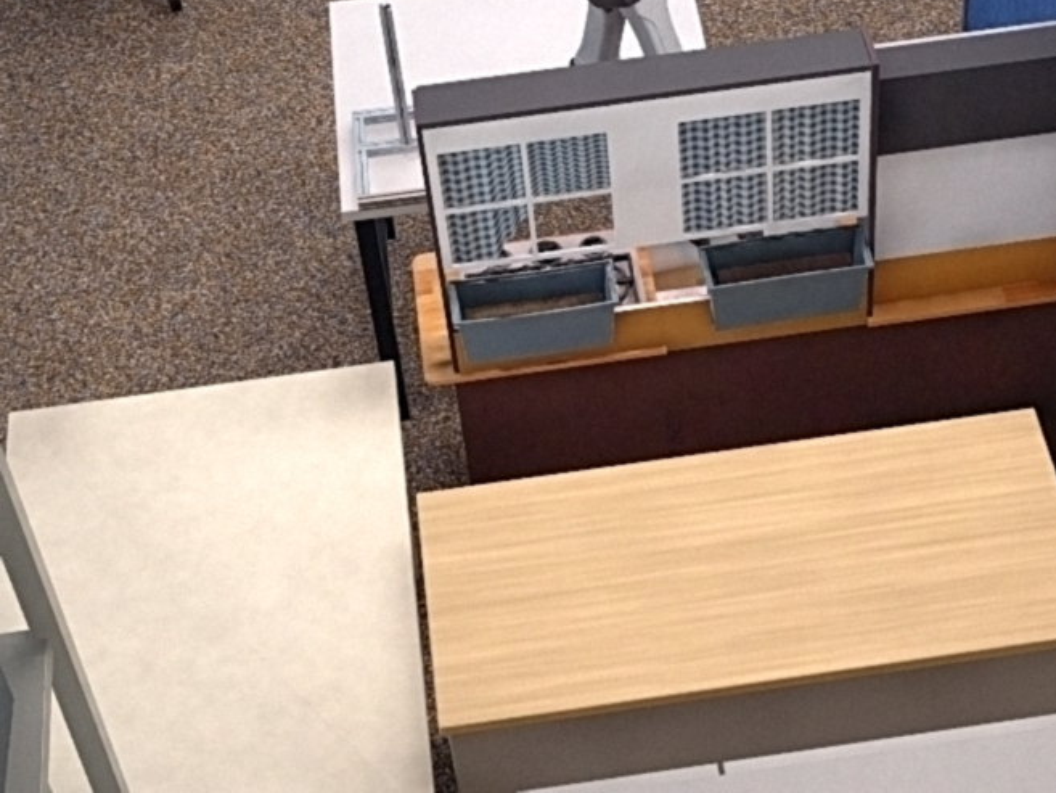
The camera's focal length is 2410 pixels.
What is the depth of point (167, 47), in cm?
524.4
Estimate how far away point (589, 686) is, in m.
3.30
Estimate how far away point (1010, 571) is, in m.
3.39
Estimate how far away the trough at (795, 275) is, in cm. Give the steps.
Actual span ≈ 25.9 cm
Opposite edges: (707, 288), (874, 264)
Span in the image = √((874 − 707)² + (288 − 264)²) = 169 px
Distance from the camera = focal length × actual span / span in the image = 2410 × 25.9 / 169 = 369.3 cm
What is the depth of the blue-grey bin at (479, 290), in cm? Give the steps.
Actual span ≈ 25.3 cm
Opposite edges: (453, 323), (618, 301)
Span in the image = √((618 − 453)² + (323 − 301)²) = 166 px
Distance from the camera = focal length × actual span / span in the image = 2410 × 25.3 / 166 = 367.3 cm
